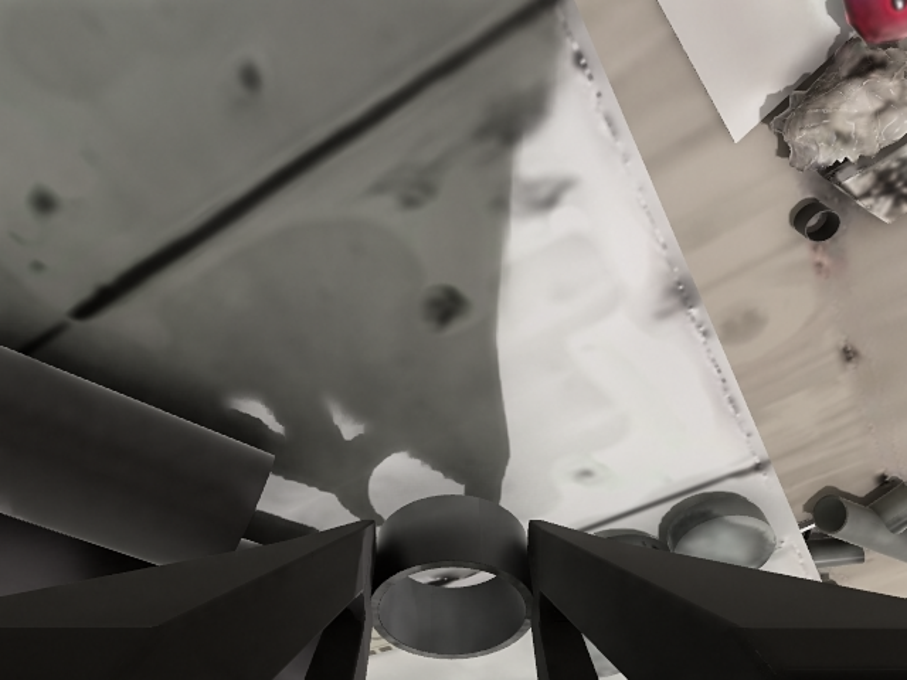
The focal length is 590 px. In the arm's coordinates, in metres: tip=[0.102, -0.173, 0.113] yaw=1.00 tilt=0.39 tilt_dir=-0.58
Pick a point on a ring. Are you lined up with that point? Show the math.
Ring: at (818, 237)
Going straight down, the gripper lands at: (452, 490)
Error right in the picture ≈ 0.239 m
Error up in the picture ≈ -0.056 m (measured in the arm's xy plane; from this camera angle, the point appears above the landing spot)
Picture right, in the arm's axes = (cos(yaw), sin(yaw)) = (cos(1.00), sin(1.00)) = (0.540, 0.841)
Picture up, in the arm's axes = (-sin(yaw), cos(yaw)) = (-0.841, 0.540)
Move = error right × picture right + error up × picture up = 0.239 × (0.540, 0.841) + (-0.056) × (-0.841, 0.540) = (0.176, 0.171) m
Target = tip + move = (0.102, -0.173) + (0.176, 0.171) = (0.278, -0.002) m
Length of the move = √(0.176² + 0.171²) = 0.245 m
Lined up (within 0.02 m)? 0.245 ≥ 0.02, so no
